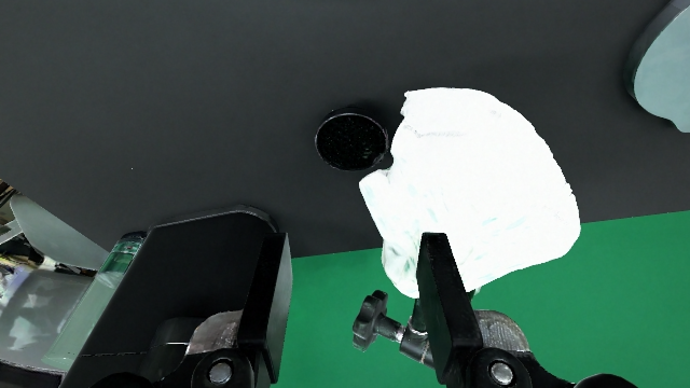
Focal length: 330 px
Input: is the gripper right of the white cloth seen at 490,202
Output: no
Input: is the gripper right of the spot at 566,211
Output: no
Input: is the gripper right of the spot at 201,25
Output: yes
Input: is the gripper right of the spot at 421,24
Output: no
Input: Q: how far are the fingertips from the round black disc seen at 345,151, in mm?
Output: About 306 mm from the round black disc seen at 345,151.
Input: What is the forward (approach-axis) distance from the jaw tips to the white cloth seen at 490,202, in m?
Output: Approximately 0.093 m.
